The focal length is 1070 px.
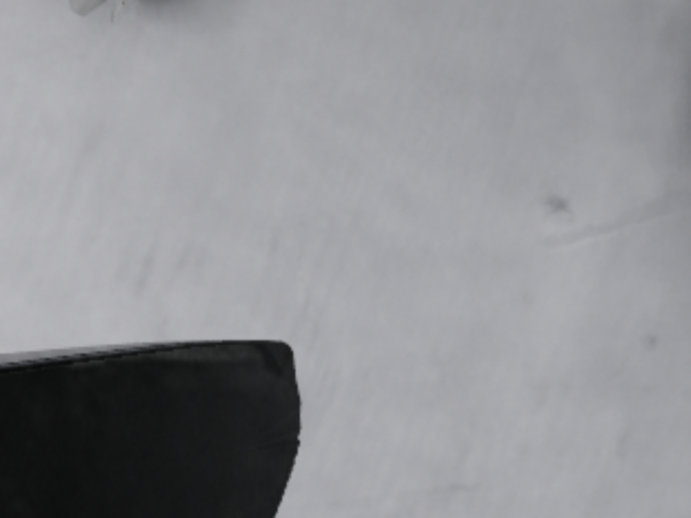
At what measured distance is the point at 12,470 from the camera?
2.96 inches

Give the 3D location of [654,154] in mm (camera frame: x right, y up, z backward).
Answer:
(58, 19, -199)

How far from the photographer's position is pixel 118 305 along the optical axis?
0.247 meters

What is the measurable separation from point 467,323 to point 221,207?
0.056m

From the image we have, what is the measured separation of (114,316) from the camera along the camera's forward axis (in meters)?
0.248

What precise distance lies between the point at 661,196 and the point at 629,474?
56 mm

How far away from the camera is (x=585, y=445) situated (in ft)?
0.708

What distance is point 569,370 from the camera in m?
0.214

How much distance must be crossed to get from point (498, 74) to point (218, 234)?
6.7 centimetres

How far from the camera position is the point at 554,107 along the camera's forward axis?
20.5cm

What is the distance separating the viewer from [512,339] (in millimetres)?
217

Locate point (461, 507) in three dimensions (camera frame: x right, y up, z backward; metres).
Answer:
(0.025, -0.050, -0.228)

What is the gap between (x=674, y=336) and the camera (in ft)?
0.671

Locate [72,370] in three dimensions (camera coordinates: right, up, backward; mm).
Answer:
(-17, -7, -81)

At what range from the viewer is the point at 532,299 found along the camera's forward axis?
0.214 meters
